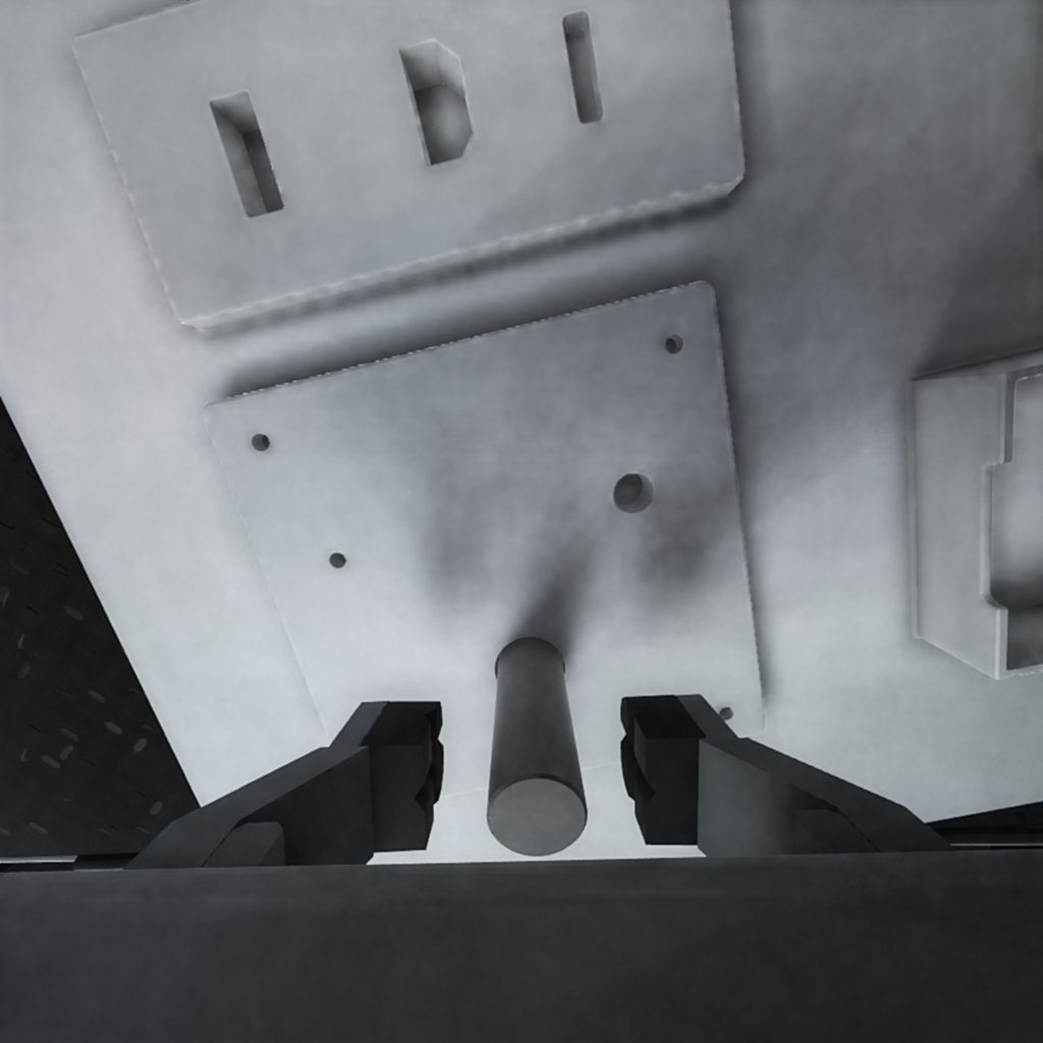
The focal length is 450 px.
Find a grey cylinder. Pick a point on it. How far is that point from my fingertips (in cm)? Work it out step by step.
Where the fingertips would meet: pixel (531, 729), depth ≈ 8.8 cm
Grey cylinder: pixel (520, 761), depth ≈ 7.1 cm
Ahead = object depth - fingertip depth = 7.1 - 8.8 = -1.7 cm
Right of the fingertips ≈ -0.2 cm
Down from the fingertips ≈ -0.3 cm
Total distance = √(ahead² + right² + down²) = √((-1.7)² + (-0.2)² + (-0.3)²) = 1.7 cm
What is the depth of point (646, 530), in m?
0.102
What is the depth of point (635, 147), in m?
0.084
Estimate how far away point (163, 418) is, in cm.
10.3
